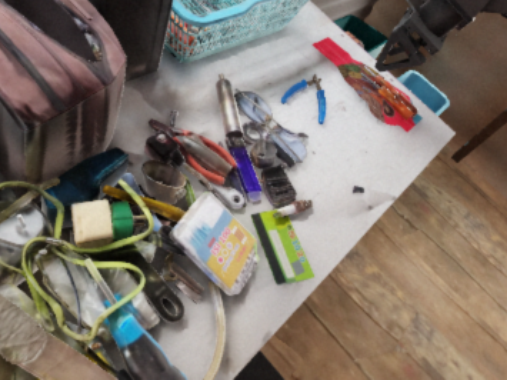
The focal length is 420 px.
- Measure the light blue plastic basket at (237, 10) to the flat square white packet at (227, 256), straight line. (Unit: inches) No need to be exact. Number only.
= 13
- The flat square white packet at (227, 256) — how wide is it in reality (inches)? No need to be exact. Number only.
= 4
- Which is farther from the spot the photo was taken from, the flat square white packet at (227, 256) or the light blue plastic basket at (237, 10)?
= light blue plastic basket
